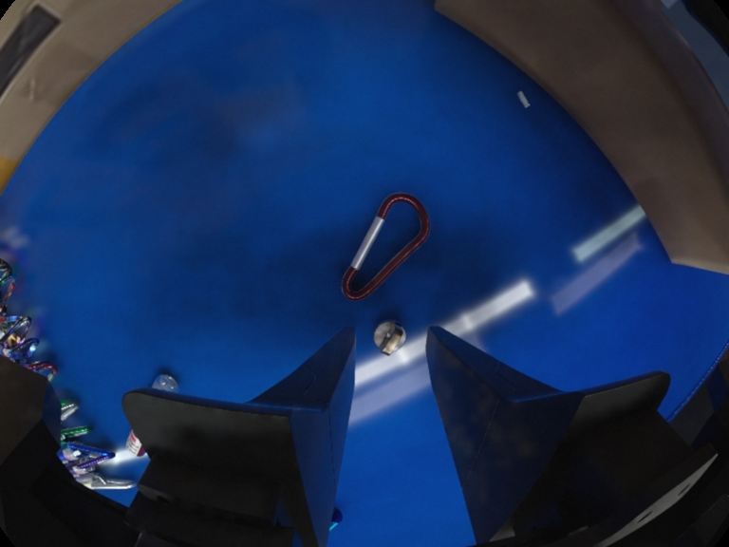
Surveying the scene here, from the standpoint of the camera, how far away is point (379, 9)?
102 mm

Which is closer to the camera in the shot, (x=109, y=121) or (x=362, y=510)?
(x=109, y=121)

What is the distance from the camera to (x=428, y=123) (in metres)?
0.11

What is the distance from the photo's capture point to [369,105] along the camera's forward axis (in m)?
0.11

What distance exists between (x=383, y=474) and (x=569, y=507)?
11.7 cm

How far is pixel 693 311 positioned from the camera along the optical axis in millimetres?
125

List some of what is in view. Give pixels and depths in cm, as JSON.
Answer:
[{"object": "dark red carabiner clip", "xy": [361, 294], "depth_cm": 11.4}, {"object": "purple clip", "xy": [84, 463], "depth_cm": 11.0}]

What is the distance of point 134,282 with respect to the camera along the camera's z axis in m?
0.12

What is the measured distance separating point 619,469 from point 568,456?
0.035 ft

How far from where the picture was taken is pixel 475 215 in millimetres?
115

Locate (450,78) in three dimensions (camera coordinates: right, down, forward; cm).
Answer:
(3.6, -8.2, 10.7)

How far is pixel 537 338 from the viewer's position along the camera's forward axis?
12.2 centimetres

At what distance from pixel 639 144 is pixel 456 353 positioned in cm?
11.8

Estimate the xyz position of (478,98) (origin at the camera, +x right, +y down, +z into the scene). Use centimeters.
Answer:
(4.8, -7.4, 10.8)

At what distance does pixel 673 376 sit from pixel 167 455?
276 millimetres

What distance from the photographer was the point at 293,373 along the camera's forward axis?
67 millimetres

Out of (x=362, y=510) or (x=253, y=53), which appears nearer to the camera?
(x=253, y=53)
